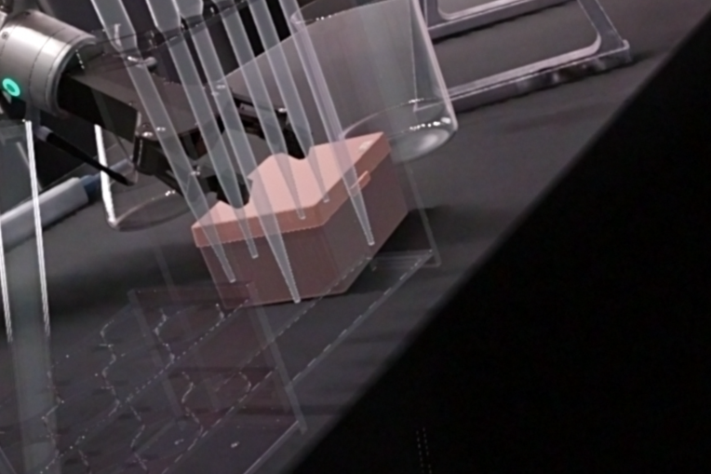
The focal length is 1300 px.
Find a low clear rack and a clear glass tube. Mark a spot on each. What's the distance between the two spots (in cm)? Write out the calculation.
Low clear rack: at (205, 392), depth ≈ 60.5 cm
Clear glass tube: at (31, 357), depth ≈ 51.8 cm
Gap across the image ≈ 7.3 cm
Depth gap = 60.5 - 51.8 = 8.7 cm
Distance = sqrt(gap across the image^2 + depth gap^2) = sqrt(7.3^2 + 8.7^2) = 11.4 cm
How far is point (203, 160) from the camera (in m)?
1.14
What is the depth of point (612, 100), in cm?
88.9
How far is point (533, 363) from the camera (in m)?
0.73
